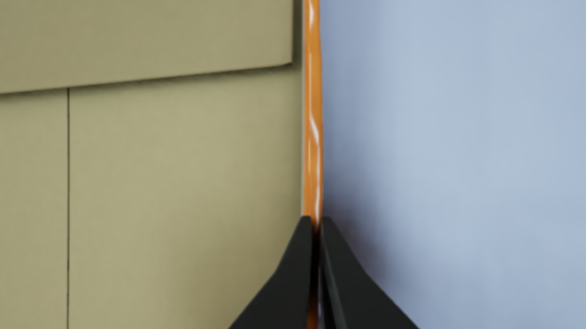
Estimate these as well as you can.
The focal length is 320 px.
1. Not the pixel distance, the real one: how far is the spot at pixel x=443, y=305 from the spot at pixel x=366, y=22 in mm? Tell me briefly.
Roughly 158 mm in a straight line.
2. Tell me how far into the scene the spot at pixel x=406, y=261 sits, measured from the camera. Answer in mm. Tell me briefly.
Somewhere near 172 mm.
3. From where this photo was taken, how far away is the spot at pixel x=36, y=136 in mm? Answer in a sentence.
That's 170 mm.
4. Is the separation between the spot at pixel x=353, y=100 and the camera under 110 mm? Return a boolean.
False
